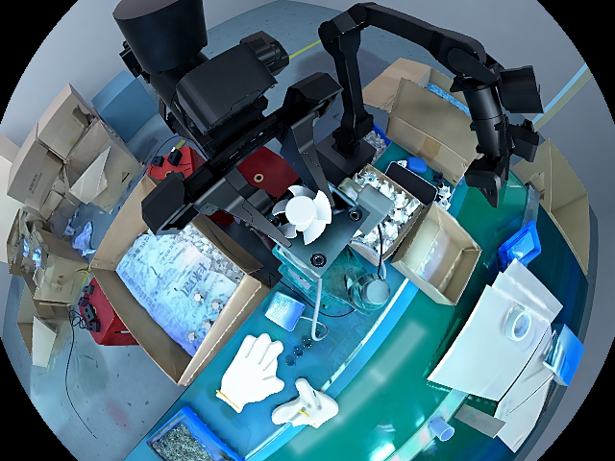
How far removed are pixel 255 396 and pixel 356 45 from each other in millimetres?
831

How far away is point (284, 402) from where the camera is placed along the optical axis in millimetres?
449

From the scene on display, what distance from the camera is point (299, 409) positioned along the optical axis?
43.5 centimetres

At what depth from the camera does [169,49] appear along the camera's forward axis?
8.9cm

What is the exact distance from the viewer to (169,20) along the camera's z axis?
0.068 m

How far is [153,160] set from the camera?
937 mm

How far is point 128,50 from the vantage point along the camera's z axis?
9.6cm

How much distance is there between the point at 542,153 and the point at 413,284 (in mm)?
1535

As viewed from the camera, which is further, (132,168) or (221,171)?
(132,168)

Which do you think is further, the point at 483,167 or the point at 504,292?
the point at 504,292

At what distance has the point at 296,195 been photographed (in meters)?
0.173

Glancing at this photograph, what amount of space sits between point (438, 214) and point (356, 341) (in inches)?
15.50

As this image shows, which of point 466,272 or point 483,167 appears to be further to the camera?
point 466,272

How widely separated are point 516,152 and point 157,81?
17.71 inches

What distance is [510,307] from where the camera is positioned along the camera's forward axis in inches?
16.74

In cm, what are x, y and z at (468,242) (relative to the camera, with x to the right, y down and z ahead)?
(44.9, 3.4, 51.3)

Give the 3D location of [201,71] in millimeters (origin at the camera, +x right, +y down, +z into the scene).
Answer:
(-51, -77, 81)
